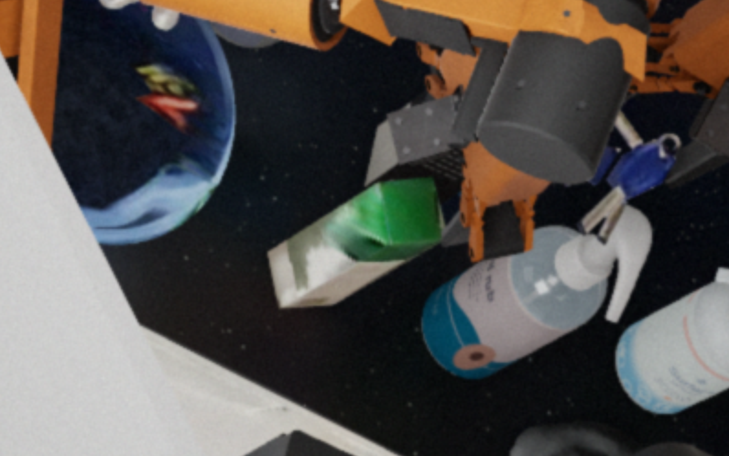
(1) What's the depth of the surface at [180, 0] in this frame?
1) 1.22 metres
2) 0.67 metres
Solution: 1
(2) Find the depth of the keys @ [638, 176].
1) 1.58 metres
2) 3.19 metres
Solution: 1
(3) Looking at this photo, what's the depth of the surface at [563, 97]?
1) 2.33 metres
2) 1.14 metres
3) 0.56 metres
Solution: 2
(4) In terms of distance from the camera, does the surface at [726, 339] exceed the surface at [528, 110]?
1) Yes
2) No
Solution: 1
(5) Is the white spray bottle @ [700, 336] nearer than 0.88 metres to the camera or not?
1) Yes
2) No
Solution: 2
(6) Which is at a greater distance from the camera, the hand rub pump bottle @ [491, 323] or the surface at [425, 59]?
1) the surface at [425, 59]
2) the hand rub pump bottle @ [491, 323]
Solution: 2
